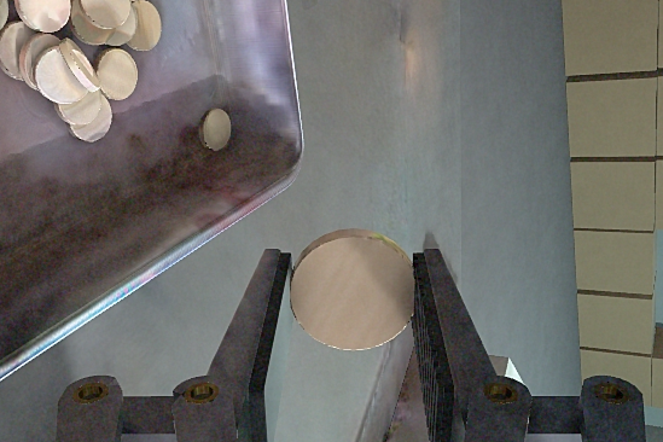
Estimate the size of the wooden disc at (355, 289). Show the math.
Actual span ≈ 3.3 cm
Edge pixels: (290, 289), (413, 289)
Span in pixels = 413 − 290 = 123 px
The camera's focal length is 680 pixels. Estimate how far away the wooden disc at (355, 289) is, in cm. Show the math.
Distance from the camera = focal length × actual span / span in pixels = 680 × 3.3 / 123 = 18.2 cm
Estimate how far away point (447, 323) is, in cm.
14.9
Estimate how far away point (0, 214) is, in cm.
42.1
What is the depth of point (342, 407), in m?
2.037
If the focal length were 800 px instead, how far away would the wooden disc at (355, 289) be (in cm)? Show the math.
Distance from the camera = focal length × actual span / span in pixels = 800 × 3.3 / 123 = 21.5 cm
